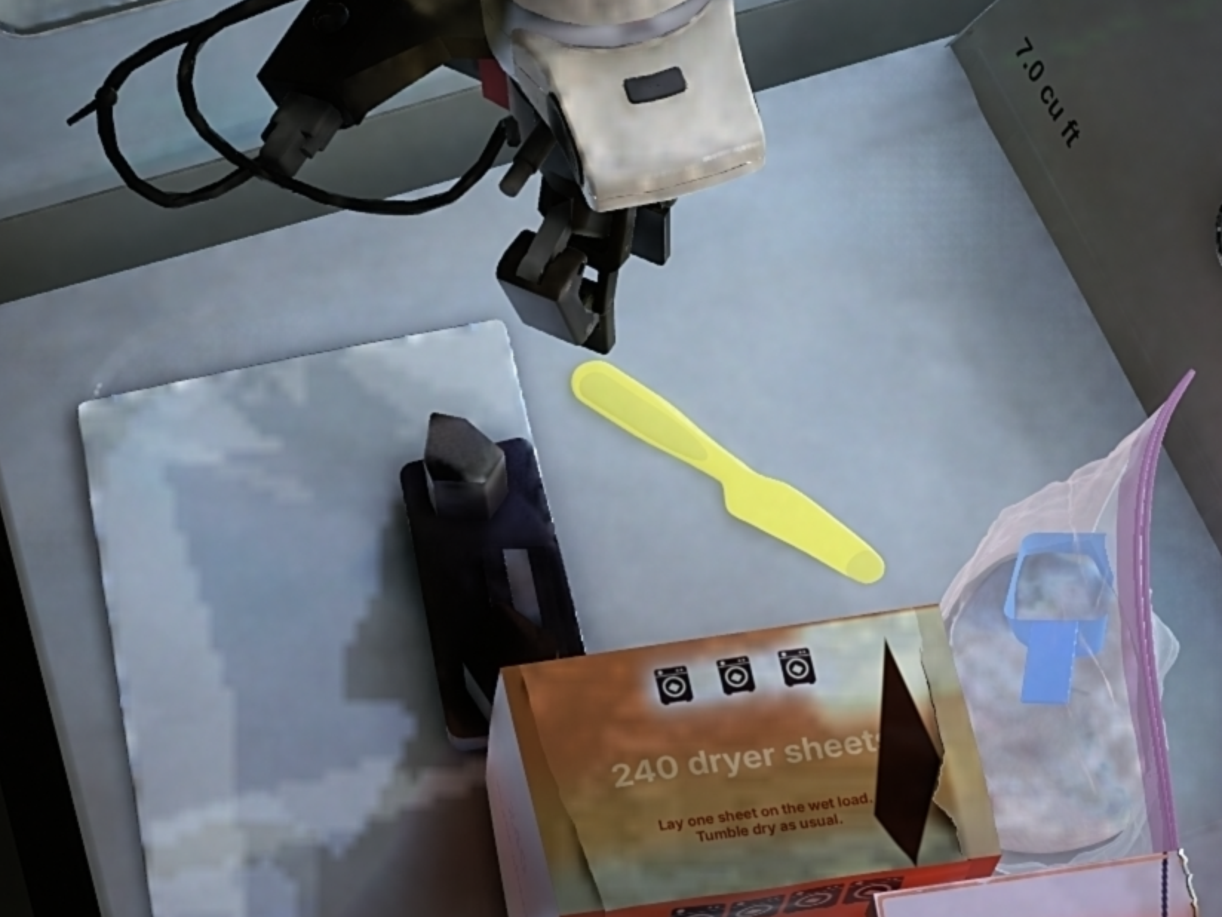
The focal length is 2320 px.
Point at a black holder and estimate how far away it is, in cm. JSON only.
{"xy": [479, 497], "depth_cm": 99.8}
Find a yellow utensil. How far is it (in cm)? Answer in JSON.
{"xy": [803, 530], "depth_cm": 103.8}
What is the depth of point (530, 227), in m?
1.116
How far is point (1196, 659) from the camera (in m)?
1.017
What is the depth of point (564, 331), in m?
0.905
